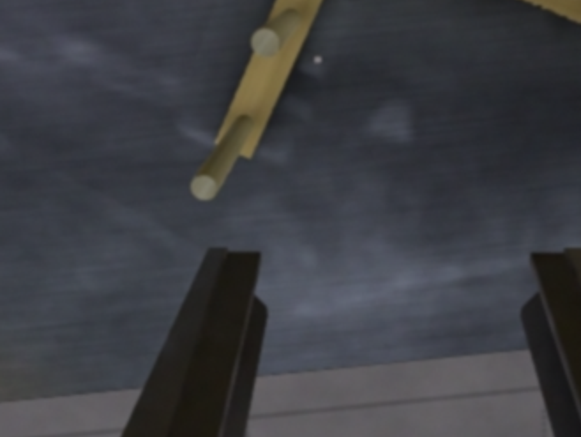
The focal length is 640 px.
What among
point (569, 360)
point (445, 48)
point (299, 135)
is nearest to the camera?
point (569, 360)

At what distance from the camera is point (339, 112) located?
309 mm

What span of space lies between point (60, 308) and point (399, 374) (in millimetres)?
974

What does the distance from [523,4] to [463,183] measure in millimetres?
91

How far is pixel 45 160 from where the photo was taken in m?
0.33

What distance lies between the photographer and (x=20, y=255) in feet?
1.16

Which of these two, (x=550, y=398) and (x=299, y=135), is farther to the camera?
(x=299, y=135)

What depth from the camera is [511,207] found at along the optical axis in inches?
12.58

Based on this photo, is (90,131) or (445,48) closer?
(445,48)

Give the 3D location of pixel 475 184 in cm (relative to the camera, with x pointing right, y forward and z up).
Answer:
(9.5, 31.7, 1.7)

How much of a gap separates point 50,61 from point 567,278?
26.5cm

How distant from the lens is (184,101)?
315 mm

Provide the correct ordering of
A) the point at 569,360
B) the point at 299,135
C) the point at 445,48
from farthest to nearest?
the point at 299,135 → the point at 445,48 → the point at 569,360

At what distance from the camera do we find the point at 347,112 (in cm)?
30.9

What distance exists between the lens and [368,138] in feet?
1.03

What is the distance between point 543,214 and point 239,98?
0.17 m

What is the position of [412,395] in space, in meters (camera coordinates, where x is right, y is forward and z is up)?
(0.244, 1.258, -0.348)

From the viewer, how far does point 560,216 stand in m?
0.32

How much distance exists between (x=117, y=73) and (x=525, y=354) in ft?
3.58

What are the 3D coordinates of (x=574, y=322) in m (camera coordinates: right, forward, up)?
(0.055, 0.119, -0.020)

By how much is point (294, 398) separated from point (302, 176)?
3.381 ft

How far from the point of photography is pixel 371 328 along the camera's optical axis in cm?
35.4

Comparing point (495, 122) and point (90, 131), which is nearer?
point (495, 122)
